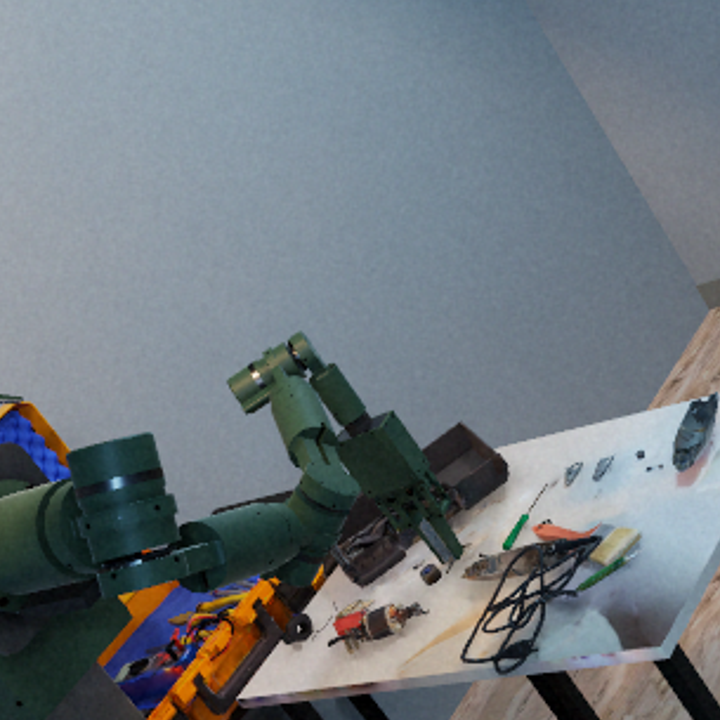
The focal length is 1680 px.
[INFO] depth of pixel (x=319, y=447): 2.0 meters
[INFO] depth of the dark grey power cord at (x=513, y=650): 1.9 meters
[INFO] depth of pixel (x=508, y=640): 2.0 meters
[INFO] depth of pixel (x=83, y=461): 1.7 meters
